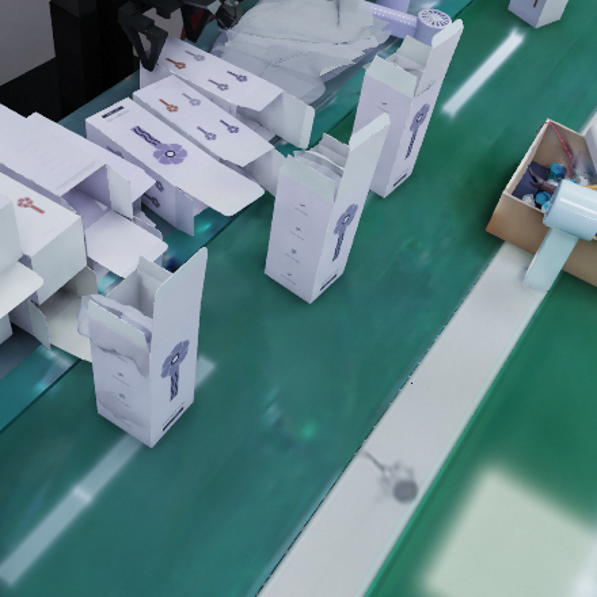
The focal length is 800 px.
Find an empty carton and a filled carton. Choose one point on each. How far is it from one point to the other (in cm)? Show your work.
Empty carton: at (133, 130), depth ≈ 99.7 cm
Filled carton: at (174, 292), depth ≈ 65.5 cm
Gap in the image plane ≈ 24.0 cm
Depth gap = 99.7 − 65.5 = 34.2 cm
Total distance = √(gap in the image plane² + depth gap²) = √(24.0² + 34.2²) = 41.8 cm
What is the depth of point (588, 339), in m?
0.99
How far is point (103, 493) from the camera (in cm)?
77.5
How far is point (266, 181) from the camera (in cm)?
105.9
